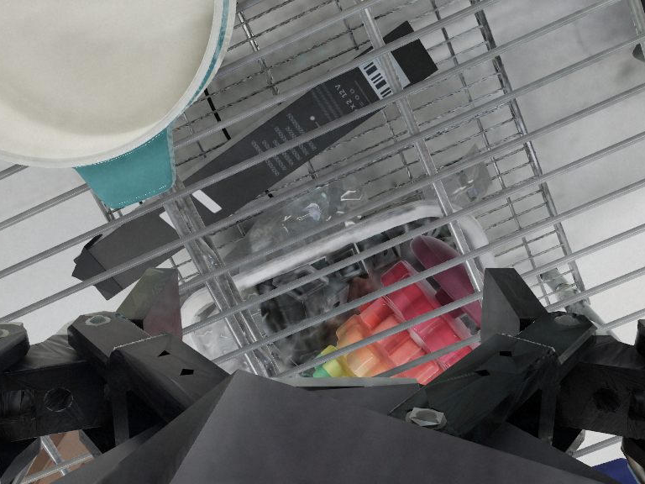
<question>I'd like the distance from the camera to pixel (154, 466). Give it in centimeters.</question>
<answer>The depth is 6.6 cm.</answer>
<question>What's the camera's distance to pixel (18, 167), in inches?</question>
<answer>Roughly 12.5 in from the viewpoint.</answer>
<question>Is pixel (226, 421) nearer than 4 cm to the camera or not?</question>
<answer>No</answer>
